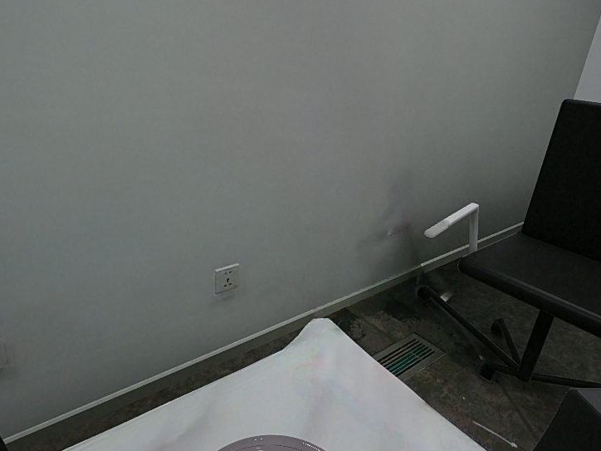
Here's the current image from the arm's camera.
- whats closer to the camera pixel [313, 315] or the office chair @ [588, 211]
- the office chair @ [588, 211]
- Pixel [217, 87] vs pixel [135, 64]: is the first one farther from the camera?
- yes
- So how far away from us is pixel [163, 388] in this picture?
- roughly 1.36 m
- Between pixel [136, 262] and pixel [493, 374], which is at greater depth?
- pixel [493, 374]
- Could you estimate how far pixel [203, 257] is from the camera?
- roughly 1.29 m
